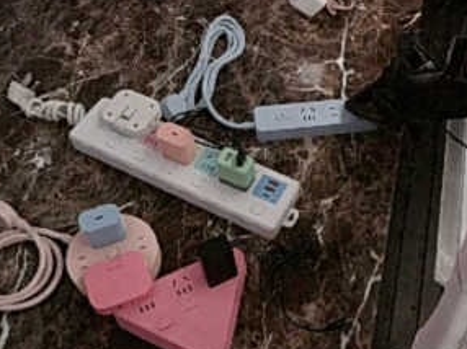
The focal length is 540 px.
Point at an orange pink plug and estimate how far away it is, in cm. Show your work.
Position in the image: (170, 144)
Opposite edges: (156, 136), (195, 151)
Size in pixels = √((195 − 156)² + (151 − 136)²) = 42 px
Physical size ≈ 5.2 cm
Distance = focal length × physical size / size in pixels = 540 × 5.2 / 42 = 66.9 cm
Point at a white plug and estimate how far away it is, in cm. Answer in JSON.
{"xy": [309, 0], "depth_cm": 86.1}
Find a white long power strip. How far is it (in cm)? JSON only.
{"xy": [247, 211], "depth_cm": 65.1}
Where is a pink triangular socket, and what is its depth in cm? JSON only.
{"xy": [175, 320], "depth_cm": 56.3}
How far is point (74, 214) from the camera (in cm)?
67.0
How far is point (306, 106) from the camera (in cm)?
75.2
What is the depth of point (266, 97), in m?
0.795
